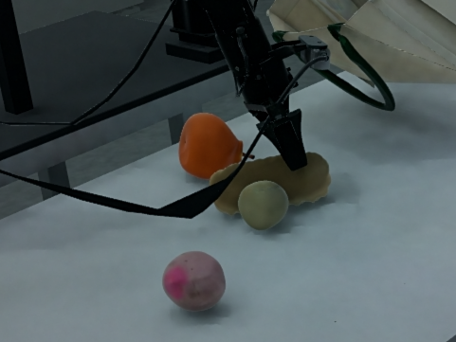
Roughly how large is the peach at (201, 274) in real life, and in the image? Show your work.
Physical span ≈ 6.4 cm
Opposite edges: (173, 303), (217, 259)
Span in the image = √((217 − 173)² + (303 − 259)²) = 62 px
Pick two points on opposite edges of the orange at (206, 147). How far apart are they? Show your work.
Physical span ≈ 8.2 cm
Opposite edges: (184, 169), (228, 126)
Span in the image = √((228 − 184)² + (169 − 126)²) = 62 px
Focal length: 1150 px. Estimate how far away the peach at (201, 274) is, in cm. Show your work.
Distance from the camera = focal length × physical span / span in the image = 1150 × 6.4 / 62 = 118.7 cm
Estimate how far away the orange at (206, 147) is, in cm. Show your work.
Distance from the camera = focal length × physical span / span in the image = 1150 × 8.2 / 62 = 152.1 cm
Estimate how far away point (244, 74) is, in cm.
137.3
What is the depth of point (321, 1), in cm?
169.4
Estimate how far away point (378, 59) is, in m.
1.602
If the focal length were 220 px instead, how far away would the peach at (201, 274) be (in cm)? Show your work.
Distance from the camera = focal length × physical span / span in the image = 220 × 6.4 / 62 = 22.7 cm
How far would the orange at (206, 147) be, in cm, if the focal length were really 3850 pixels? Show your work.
Distance from the camera = focal length × physical span / span in the image = 3850 × 8.2 / 62 = 509.2 cm
